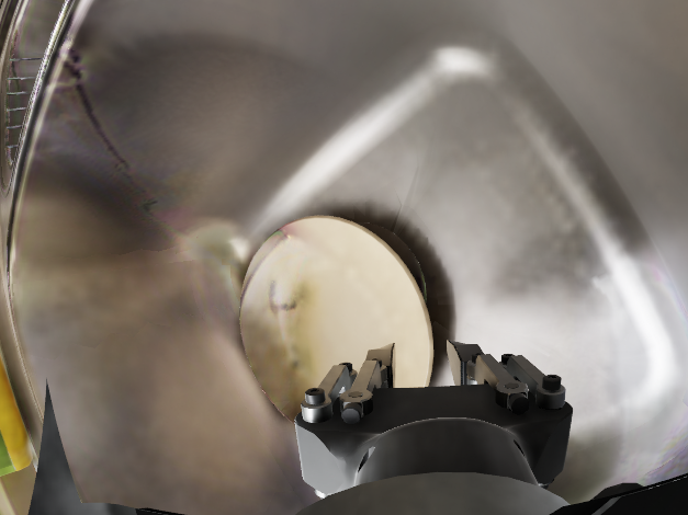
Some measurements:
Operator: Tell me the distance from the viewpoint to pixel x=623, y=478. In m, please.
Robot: 0.163 m
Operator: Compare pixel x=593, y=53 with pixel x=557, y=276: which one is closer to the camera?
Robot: Pixel x=593, y=53
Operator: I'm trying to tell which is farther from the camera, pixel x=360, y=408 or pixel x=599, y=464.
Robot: Pixel x=599, y=464
